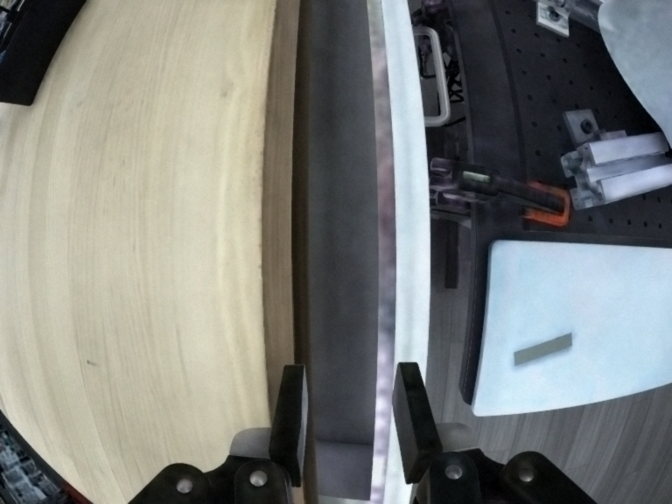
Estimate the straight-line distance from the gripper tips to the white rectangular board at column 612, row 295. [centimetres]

25.4 centimetres.

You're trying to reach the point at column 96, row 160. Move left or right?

Left.

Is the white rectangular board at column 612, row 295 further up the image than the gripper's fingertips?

Yes.

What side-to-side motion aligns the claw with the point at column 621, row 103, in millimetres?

Right by 273 millimetres.

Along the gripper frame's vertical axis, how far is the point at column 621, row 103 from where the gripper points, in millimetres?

Up by 150 millimetres.

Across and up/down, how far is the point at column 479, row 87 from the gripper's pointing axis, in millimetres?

Right by 120 millimetres, then up by 134 millimetres.

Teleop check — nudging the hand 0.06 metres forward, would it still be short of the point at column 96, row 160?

Yes.

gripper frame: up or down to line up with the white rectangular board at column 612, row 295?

Down.

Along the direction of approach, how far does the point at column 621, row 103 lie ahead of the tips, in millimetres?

140 millimetres.

